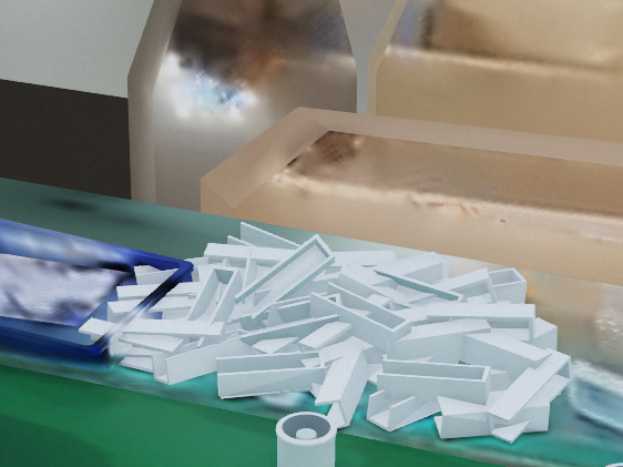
Along the viewing direction, how far away is the surface at (602, 162), in metres? Number only.
=> 2.78
Along the viewing direction, how far away is the surface at (426, 223), in metres? Number only.
=> 2.88
Along the viewing direction, how far away is the surface at (513, 83), in metres? Number only.
=> 3.34
